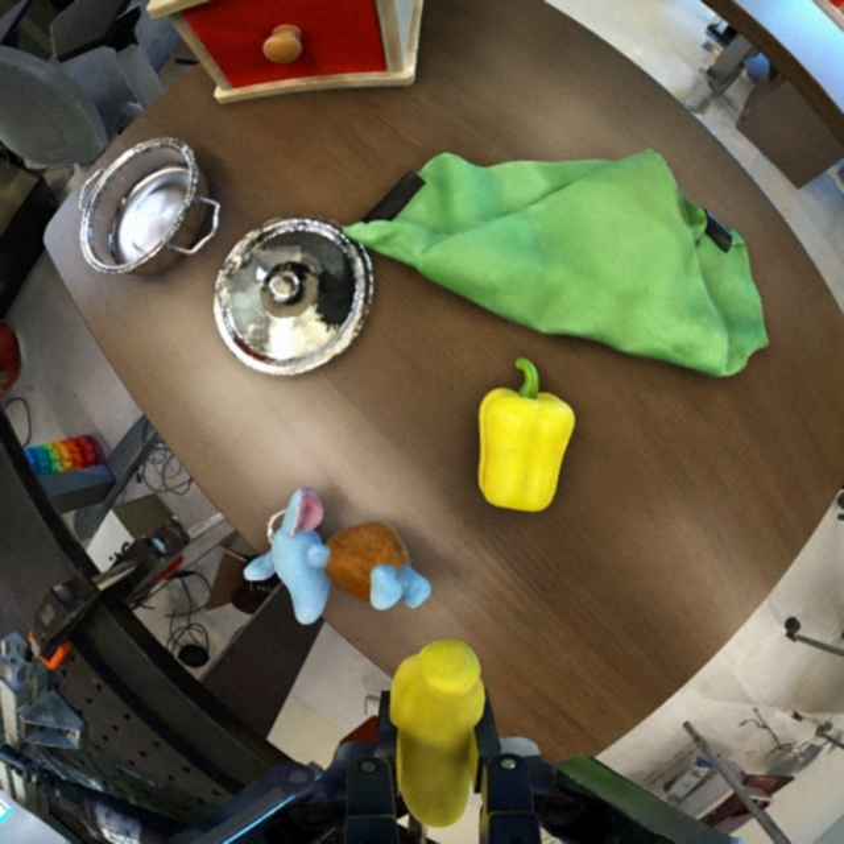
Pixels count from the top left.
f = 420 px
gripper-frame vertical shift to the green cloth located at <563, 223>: up by 22.1 cm
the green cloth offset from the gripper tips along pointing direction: 8.7 cm
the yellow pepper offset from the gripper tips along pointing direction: 6.1 cm
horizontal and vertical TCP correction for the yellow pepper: right by 3.7 cm, then up by 8.5 cm
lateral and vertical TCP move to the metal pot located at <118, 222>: left by 22.9 cm, then up by 25.4 cm
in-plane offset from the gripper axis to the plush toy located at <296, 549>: left by 6.9 cm, then up by 4.2 cm
